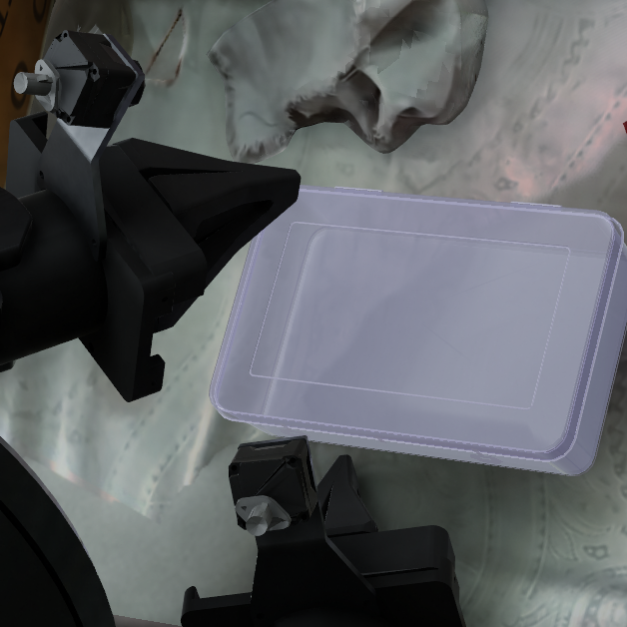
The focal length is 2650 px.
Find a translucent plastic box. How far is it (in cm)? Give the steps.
Position in the image: (385, 344)
Endpoints: (234, 296), (621, 348)
Size in the image = sqrt((621 - 234)**2 + (348 - 296)**2) = 390 px
Physical size ~ 16.1 cm
Depth = focal length * physical size / size in the image = 2650 * 16.1 / 390 = 109.4 cm
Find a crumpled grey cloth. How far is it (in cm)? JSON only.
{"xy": [270, 59], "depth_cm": 112.7}
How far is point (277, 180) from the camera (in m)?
1.034
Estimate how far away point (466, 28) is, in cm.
109.9
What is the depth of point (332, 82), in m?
1.093
